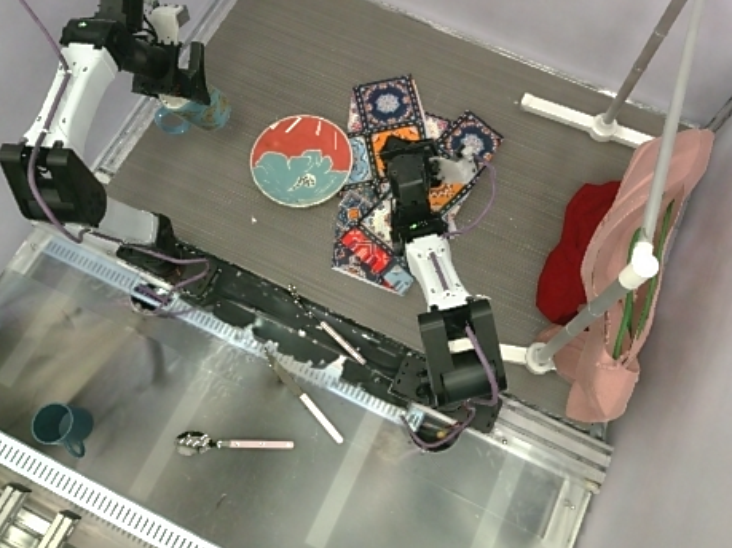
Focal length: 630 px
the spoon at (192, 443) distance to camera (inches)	46.7
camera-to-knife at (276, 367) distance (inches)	47.8
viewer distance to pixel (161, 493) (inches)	46.1
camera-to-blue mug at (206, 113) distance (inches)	47.5
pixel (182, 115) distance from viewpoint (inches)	46.7
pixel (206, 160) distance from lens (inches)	53.9
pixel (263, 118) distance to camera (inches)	54.7
